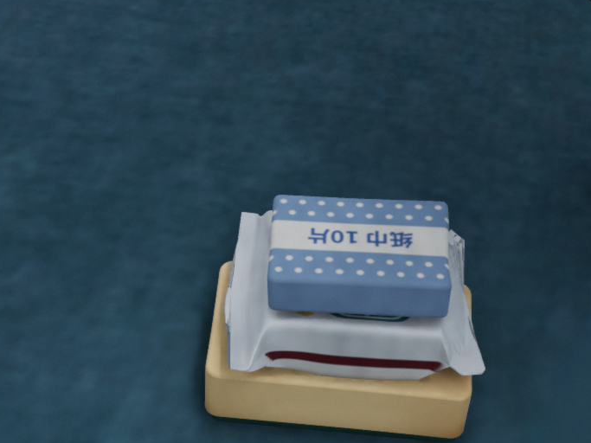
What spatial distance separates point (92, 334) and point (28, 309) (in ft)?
0.109

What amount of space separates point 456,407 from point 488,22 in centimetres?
30.7

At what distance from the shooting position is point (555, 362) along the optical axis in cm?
63.1

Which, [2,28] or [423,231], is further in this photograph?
[2,28]

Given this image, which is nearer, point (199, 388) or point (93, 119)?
point (199, 388)

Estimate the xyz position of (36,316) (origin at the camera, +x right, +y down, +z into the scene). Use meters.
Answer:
(-0.118, 0.043, 0.634)

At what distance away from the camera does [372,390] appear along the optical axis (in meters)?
0.575

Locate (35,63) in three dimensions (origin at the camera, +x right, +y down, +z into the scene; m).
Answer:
(-0.143, -0.087, 0.765)

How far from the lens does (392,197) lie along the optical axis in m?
0.703

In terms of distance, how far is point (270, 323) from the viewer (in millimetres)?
561

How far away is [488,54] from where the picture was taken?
791 millimetres

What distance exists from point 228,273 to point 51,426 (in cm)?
10.1

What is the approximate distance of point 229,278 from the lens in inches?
23.52

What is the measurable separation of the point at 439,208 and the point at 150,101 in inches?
8.60

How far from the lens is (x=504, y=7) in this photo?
32.44 inches

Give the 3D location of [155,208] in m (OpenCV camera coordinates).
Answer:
(-0.069, -0.006, 0.689)

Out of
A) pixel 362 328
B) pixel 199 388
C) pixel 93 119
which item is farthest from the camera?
pixel 93 119

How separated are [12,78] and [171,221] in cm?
14.1

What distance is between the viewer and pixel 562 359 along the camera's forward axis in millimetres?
632

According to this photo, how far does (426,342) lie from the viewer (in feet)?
1.843

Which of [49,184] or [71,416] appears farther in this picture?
[49,184]

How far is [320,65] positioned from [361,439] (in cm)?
25.6

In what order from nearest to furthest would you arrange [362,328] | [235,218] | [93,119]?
1. [362,328]
2. [235,218]
3. [93,119]
